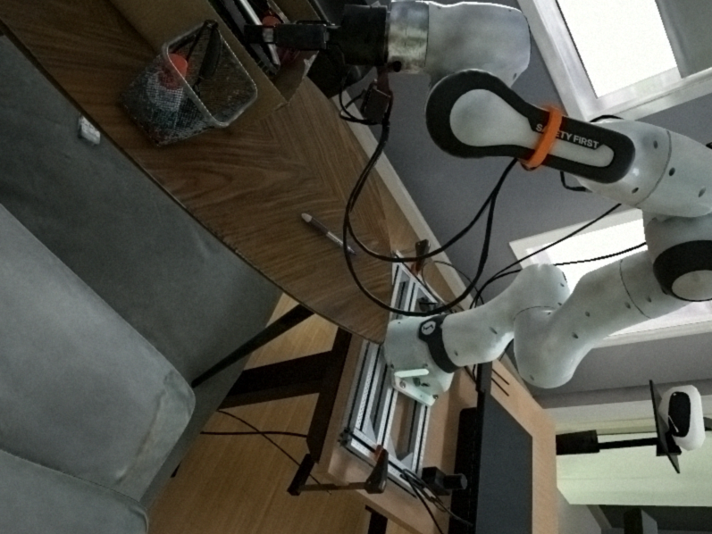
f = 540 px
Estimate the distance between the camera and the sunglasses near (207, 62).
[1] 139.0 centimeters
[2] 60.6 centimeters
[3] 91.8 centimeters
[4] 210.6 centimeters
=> [2]
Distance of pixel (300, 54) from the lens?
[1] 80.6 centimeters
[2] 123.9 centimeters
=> [1]
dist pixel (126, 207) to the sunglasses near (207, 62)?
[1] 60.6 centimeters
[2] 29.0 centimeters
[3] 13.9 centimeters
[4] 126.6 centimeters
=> [1]
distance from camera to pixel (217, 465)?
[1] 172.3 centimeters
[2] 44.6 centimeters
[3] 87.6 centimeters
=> [1]
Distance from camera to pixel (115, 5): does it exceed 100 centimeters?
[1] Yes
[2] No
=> [2]
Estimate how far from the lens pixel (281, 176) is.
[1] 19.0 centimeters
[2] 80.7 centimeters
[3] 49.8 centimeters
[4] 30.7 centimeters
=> [2]
